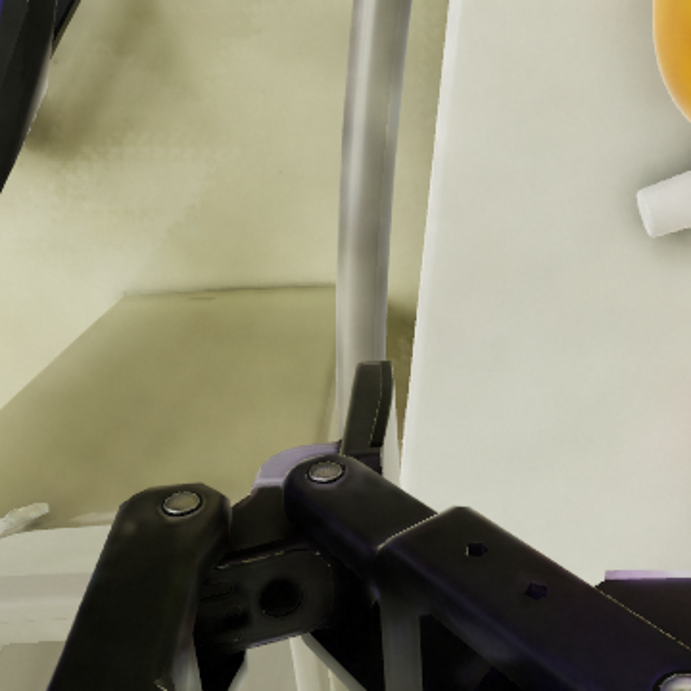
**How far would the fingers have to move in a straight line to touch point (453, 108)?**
12.9 cm

